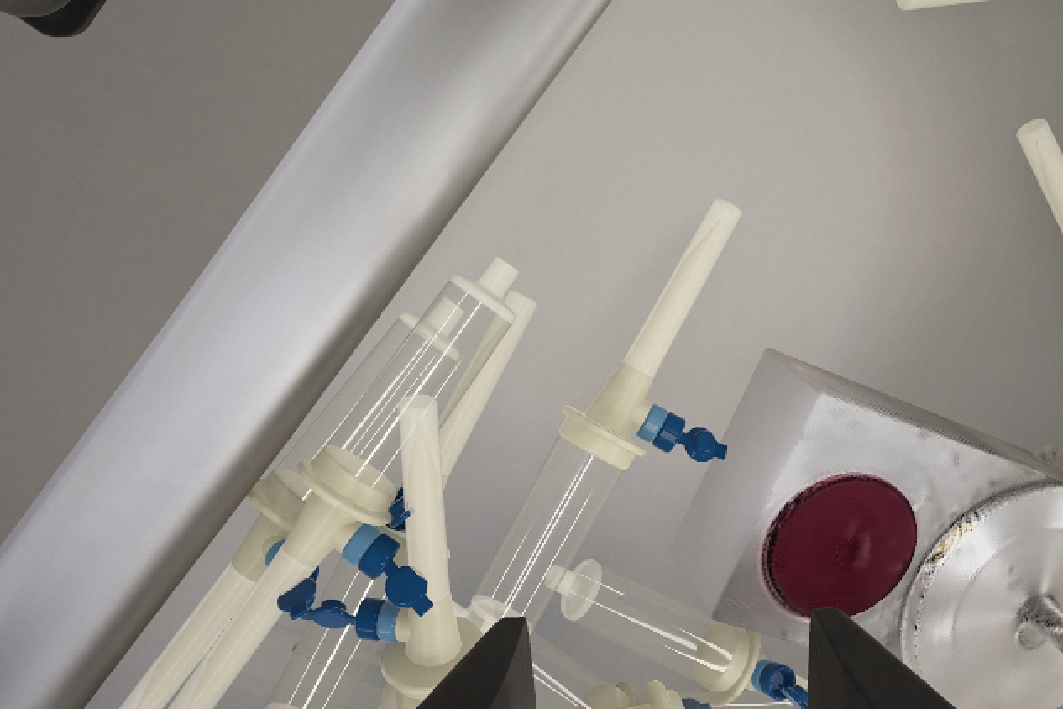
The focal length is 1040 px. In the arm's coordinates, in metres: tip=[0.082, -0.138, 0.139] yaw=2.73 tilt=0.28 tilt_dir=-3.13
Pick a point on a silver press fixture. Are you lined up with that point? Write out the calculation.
Silver press fixture: at (1000, 585)
Going straight down, the gripper lands at: (527, 375)
Gap right in the image ~ 0.086 m
Gap up in the image ~ -0.044 m
Image right, in the arm's axes = (cos(yaw), sin(yaw)) = (cos(2.73), sin(2.73)) = (-0.916, 0.400)
Image up, in the arm's axes = (-sin(yaw), cos(yaw)) = (-0.400, -0.916)
Move = gap right * image right + gap up * image up = 0.086 * (-0.916, 0.400) + (-0.044) * (-0.400, -0.916) = (-0.061, 0.075) m
New position = tip + move = (0.082, -0.138) + (-0.061, 0.075) = (0.021, -0.063) m
Distance to move = sqrt((-0.061)**2 + 0.075**2) = 0.097 m
Lined up (within 0.02 m)? 0.097 >= 0.02, so no
